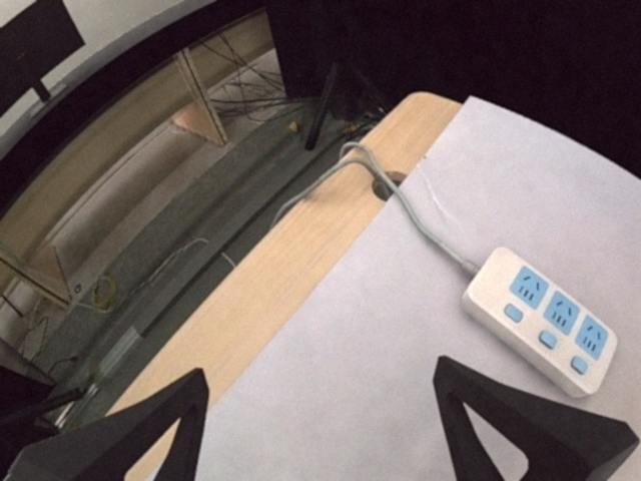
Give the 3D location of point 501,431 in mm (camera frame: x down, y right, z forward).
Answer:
(50, 47, 61)

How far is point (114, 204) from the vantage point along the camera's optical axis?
5.040ft

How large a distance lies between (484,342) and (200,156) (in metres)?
1.66

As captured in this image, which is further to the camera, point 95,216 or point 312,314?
point 95,216

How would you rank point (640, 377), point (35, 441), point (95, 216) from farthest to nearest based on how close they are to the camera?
1. point (95, 216)
2. point (35, 441)
3. point (640, 377)

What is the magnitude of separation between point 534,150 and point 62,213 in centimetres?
164.8

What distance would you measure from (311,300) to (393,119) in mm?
347

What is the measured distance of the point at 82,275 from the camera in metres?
1.29

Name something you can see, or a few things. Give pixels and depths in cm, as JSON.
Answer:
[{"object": "grey cable", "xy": [283, 207], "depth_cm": 43.6}, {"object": "white power strip", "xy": [572, 334], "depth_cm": 21.0}]

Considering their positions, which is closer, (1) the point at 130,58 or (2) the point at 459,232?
(2) the point at 459,232

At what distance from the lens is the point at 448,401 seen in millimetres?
95

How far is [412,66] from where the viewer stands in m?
1.26

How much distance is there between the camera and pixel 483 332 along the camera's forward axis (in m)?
0.26

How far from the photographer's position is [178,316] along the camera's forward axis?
1081 mm

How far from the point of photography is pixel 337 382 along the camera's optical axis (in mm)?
263

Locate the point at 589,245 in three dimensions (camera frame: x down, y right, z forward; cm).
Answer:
(0.5, 32.7, 28.1)

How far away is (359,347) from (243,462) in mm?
156

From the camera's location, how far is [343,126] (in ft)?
4.80
